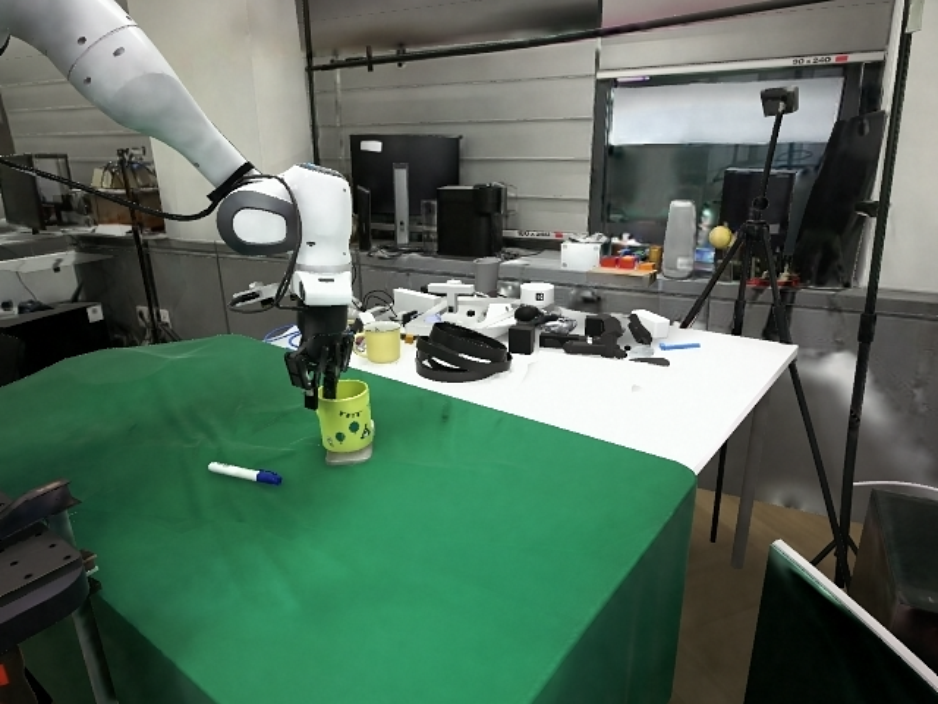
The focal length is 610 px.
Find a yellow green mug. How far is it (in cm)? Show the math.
Pixel: (348, 418)
Edges: (319, 418), (370, 413)
Size in pixels = sqrt((370 - 319)^2 + (418 - 413)^2) = 51 px
Real size ≈ 8.2 cm
Distance from the camera = focal length * real size / size in pixels = 610 * 8.2 / 51 = 98.1 cm
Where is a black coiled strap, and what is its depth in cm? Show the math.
Pixel: (443, 376)
Edges: (415, 367), (477, 380)
Size in pixels = sqrt((477 - 415)^2 + (380 - 367)^2) = 63 px
Real size ≈ 15.4 cm
Distance from the camera = focal length * real size / size in pixels = 610 * 15.4 / 63 = 149.1 cm
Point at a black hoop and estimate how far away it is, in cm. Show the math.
Pixel: (447, 339)
Edges: (431, 330), (505, 354)
Size in pixels = sqrt((505 - 431)^2 + (354 - 330)^2) = 78 px
Real size ≈ 18.2 cm
Distance from the camera = focal length * real size / size in pixels = 610 * 18.2 / 78 = 142.3 cm
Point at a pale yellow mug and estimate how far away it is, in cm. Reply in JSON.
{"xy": [377, 342], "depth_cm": 148.3}
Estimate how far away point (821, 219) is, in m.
1.985
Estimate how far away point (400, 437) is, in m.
1.072
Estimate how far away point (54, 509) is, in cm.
58.3
